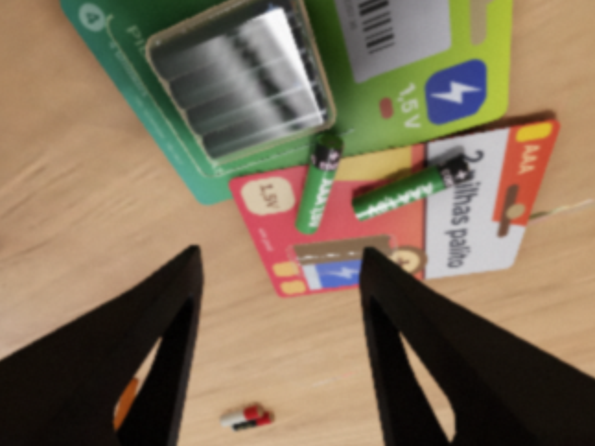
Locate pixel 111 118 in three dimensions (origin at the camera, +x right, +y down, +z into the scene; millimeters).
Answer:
(-68, -38, 137)

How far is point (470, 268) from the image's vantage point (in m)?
0.20

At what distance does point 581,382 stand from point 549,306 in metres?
0.21

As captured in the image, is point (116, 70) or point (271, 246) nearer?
point (116, 70)

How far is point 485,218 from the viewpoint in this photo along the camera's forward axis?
17.5cm

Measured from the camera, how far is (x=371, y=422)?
0.38m

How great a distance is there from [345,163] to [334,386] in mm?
224

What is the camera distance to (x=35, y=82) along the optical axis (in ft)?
0.41

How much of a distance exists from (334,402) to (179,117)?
290 mm

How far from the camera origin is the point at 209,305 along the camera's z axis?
0.742 feet

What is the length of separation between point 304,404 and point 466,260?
0.709 ft

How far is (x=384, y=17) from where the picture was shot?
0.12 meters

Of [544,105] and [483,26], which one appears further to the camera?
[544,105]

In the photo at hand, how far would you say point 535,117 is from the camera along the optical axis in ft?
0.47

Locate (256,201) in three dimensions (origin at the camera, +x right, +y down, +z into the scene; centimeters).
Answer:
(-1.7, -0.9, 16.3)

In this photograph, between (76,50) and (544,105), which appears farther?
(544,105)

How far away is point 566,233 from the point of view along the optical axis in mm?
190
